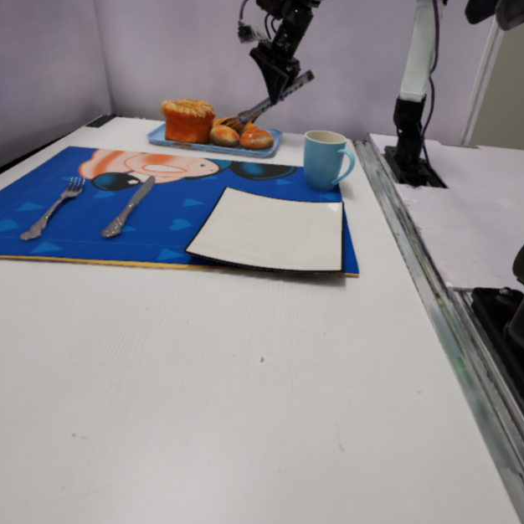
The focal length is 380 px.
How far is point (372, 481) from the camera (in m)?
0.308
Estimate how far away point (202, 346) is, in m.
0.405
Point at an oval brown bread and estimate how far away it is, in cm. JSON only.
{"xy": [259, 141], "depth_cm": 92.5}
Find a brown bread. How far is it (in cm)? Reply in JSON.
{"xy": [182, 127], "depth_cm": 87.7}
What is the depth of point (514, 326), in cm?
42.0
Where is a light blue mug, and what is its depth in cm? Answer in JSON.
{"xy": [321, 157], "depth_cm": 73.1}
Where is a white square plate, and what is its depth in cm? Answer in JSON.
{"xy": [269, 247], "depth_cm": 56.8}
